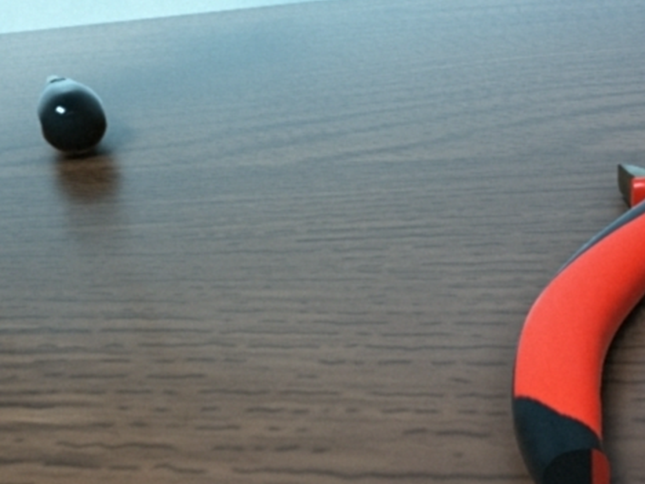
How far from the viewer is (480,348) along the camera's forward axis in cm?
13.5

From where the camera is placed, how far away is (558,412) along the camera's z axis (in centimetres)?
9.9

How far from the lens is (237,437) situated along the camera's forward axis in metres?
0.122

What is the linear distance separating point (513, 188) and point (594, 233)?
3.2 centimetres

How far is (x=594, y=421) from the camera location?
0.099m

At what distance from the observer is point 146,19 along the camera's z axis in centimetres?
60.3

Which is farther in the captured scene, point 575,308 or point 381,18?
point 381,18

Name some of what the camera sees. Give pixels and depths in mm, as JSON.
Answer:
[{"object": "red handled pliers", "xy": [565, 344], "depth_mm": 111}]

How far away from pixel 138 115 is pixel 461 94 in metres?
0.129

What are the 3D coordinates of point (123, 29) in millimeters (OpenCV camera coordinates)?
(-144, -154, 569)

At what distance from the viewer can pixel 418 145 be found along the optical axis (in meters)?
0.237

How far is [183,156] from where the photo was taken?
259 millimetres

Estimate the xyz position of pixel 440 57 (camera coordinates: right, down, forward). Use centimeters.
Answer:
(5.1, -8.0, 34.3)

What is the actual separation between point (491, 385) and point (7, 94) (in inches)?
13.57

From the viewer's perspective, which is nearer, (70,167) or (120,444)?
(120,444)

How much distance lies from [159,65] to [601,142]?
0.265 metres

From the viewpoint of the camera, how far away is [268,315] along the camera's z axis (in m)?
0.155

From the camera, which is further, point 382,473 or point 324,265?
point 324,265
